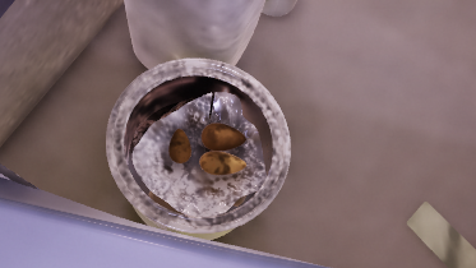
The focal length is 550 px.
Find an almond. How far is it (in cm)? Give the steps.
Location: (183, 151)
Edge pixels: (179, 129), (179, 163)
Apparent size = 163 − 129 = 34 px
Real size ≈ 1.7 cm
Depth = focal length × real size / apparent size = 550 × 1.7 / 34 = 27.5 cm
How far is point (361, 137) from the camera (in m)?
0.33
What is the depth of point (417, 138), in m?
0.33
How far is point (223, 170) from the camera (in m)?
0.26
